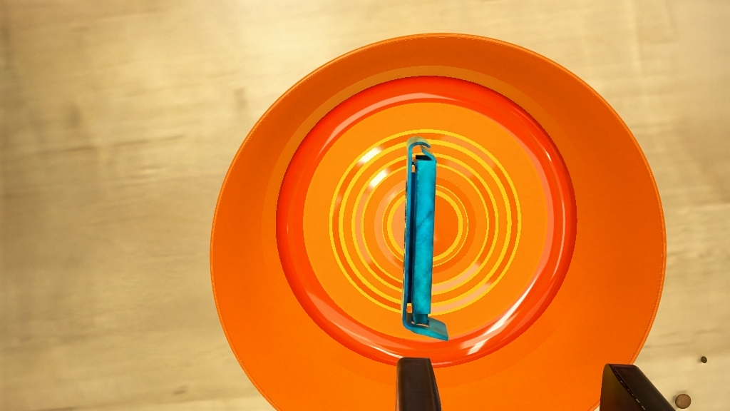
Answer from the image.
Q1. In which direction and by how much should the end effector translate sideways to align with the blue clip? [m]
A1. left by 0.018 meters

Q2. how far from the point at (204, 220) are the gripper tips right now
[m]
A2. 0.121 meters

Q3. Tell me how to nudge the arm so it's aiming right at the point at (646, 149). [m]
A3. right by 0.056 meters; up by 0.046 meters

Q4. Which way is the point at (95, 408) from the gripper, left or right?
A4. left

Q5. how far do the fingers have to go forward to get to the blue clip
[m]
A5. 0.064 meters

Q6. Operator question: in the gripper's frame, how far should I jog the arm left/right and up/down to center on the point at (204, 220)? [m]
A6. left by 0.087 meters; up by 0.022 meters

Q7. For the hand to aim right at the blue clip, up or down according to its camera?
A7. up

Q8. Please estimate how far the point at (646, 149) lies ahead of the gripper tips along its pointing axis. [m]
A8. 0.081 meters

